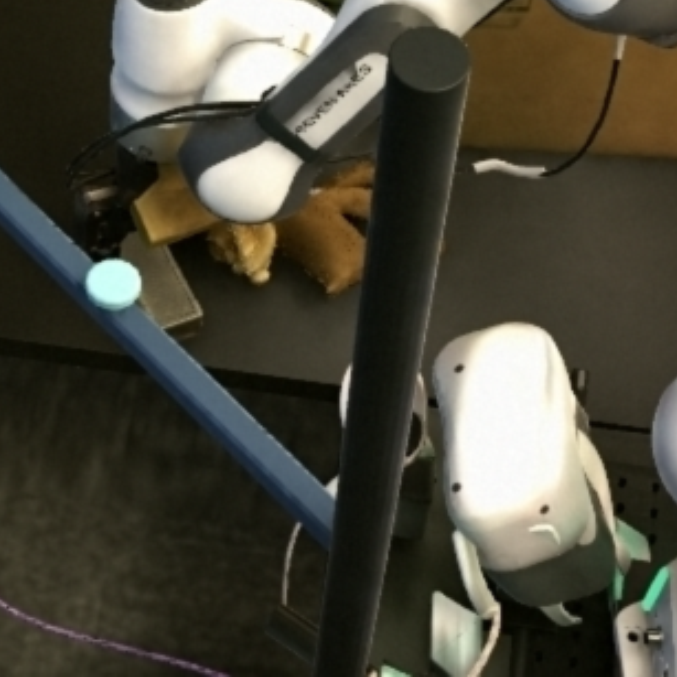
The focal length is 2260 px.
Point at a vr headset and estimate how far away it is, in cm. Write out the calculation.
Position in the image: (534, 433)
Endpoints: (452, 342), (572, 599)
Apparent size = √((572 − 452)² + (599 − 342)²) = 284 px
Real size ≈ 20.5 cm
Distance from the camera = focal length × real size / apparent size = 2260 × 20.5 / 284 = 163.1 cm
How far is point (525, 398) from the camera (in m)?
1.598
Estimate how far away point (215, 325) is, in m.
1.970
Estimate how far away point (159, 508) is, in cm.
268.6
